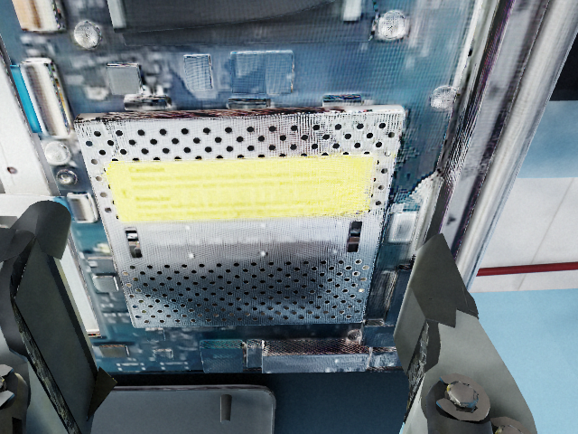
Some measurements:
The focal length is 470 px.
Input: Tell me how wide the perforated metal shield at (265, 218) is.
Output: 7.7 cm
